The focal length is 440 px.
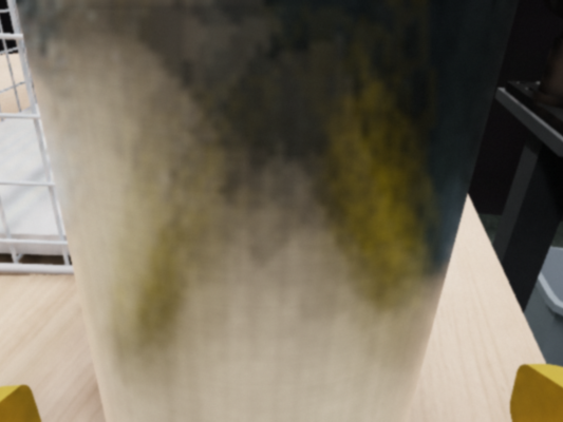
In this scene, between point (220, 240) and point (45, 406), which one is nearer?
point (220, 240)

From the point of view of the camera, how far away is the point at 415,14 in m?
0.050

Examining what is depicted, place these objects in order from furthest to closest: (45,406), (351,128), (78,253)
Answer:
(45,406), (78,253), (351,128)

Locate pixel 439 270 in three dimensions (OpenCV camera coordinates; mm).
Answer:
(29, 11, 81)

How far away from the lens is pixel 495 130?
1.306 meters

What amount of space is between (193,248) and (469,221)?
21.3cm

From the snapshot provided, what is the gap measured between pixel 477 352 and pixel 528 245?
1.293ft

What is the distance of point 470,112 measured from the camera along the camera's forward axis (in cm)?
6.5

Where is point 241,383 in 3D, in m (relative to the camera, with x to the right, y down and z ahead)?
(-0.007, 0.029, 0.072)

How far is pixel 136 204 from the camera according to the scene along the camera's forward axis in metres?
0.061

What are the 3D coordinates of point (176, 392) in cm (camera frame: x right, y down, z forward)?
(-1.8, 3.2, 7.6)

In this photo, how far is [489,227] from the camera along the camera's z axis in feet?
5.344

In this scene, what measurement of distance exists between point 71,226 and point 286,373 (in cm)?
4.5

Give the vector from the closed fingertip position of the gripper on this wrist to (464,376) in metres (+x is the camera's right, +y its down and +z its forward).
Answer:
(0.060, 0.017, 0.055)

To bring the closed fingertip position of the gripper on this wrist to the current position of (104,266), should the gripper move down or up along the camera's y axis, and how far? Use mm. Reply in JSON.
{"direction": "up", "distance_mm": 27}

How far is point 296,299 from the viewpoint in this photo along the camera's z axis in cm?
6.5

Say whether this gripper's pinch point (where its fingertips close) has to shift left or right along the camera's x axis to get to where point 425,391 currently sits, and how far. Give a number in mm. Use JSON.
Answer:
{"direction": "right", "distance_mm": 46}

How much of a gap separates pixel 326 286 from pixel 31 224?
16.4 cm

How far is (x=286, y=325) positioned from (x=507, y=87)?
1.801 feet

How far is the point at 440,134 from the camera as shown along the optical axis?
2.42 inches

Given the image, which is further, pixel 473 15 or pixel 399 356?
pixel 399 356

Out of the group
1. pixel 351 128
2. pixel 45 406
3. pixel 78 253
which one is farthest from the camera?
pixel 45 406

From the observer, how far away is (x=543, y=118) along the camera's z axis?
0.413 meters

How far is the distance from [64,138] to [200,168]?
0.95 inches

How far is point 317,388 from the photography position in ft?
0.246

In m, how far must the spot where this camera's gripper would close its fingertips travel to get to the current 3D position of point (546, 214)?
0.476
